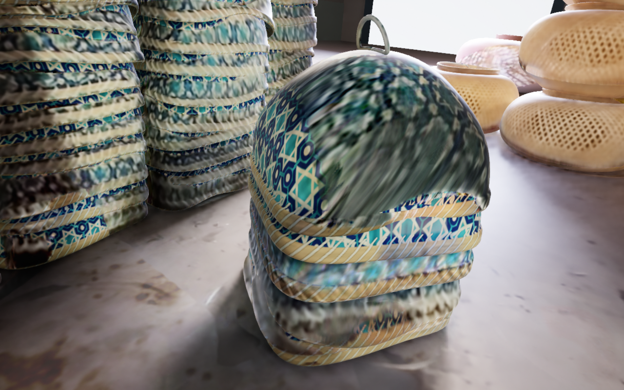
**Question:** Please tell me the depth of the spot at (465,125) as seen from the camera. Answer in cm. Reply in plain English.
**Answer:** The distance between the camera and the spot at (465,125) comes out to 33.5 cm.

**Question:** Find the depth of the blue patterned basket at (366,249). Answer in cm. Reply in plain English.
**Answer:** The z-distance from the camera to the blue patterned basket at (366,249) is 32.9 cm.

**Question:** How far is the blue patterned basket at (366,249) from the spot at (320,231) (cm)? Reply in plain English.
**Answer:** The segment joining the blue patterned basket at (366,249) and the spot at (320,231) has a length of 4.4 cm.

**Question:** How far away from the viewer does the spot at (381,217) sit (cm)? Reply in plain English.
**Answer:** The depth at the spot at (381,217) is 32.4 cm.

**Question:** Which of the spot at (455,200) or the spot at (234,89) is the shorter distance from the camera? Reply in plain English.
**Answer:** Of the spot at (455,200) and the spot at (234,89), the lower depth value goes to the spot at (455,200).

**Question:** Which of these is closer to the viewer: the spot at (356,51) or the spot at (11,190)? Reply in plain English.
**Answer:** Of the spot at (356,51) and the spot at (11,190), nearest the camera position is the spot at (356,51).

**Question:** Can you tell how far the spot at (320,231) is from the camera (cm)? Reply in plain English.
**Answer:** The depth of the spot at (320,231) is 31.4 cm.

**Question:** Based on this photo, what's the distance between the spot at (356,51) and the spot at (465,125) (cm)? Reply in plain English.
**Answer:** distance from the spot at (356,51) to the spot at (465,125) is roughly 12.0 cm

